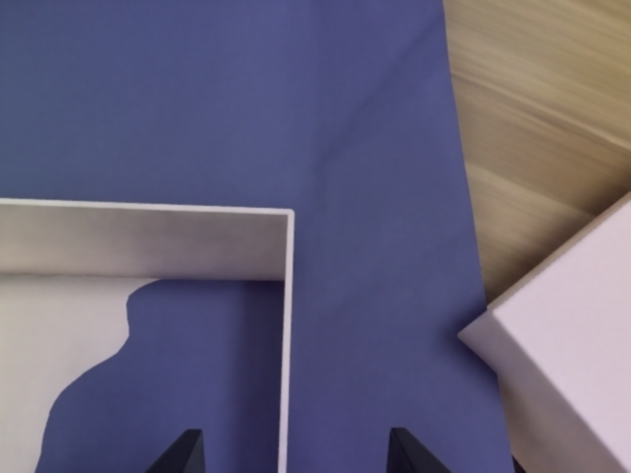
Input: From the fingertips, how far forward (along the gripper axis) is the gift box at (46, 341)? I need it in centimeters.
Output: roughly 9.2cm
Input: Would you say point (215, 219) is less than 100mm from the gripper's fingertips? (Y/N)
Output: Y
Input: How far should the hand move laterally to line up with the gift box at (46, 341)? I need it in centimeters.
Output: left 9.0cm
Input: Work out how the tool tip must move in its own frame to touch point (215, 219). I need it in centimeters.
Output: left 2.2cm, up 2.5cm, forward 6.4cm
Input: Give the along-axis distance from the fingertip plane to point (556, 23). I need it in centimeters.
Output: roughly 20.7cm
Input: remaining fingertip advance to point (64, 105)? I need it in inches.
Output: roughly 6.5in
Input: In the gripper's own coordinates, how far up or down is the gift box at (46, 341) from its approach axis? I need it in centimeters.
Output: down 3.2cm
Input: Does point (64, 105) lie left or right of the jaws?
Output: left
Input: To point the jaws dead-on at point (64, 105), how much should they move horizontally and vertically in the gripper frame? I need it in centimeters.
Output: left 9.9cm, up 4.2cm
